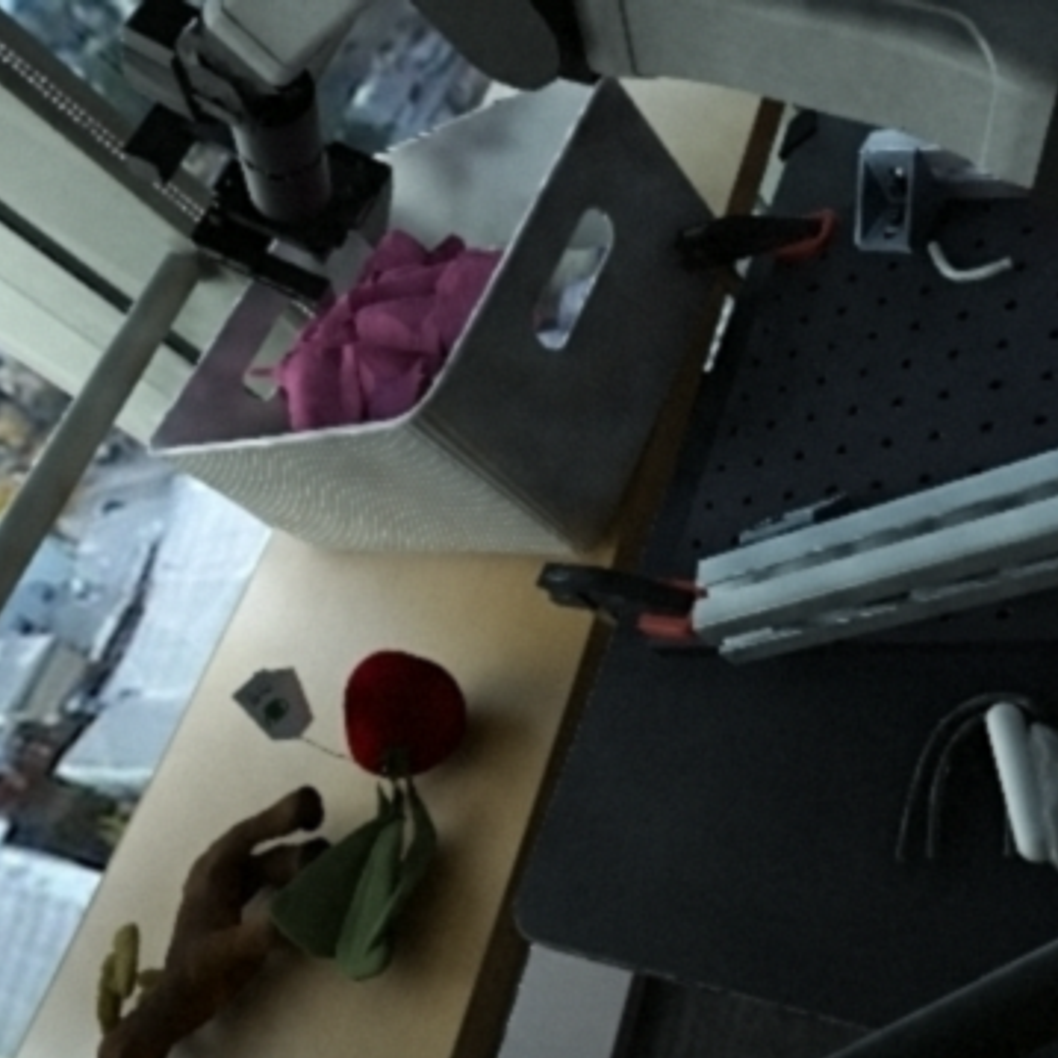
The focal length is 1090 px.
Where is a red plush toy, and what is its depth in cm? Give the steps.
Location: (346, 885)
Opposite edges: (324, 957), (428, 660)
Span in the image = sqrt((428 - 324)^2 + (957 - 660)^2) = 315 px
Physical span: about 17.6 cm
Distance = focal length * physical span / span in the image = 1090 * 17.6 / 315 = 60.9 cm
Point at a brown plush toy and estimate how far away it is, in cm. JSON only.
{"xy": [234, 959], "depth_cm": 64.5}
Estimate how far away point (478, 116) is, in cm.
78.3
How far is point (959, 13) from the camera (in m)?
0.39
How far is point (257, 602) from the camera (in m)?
0.95
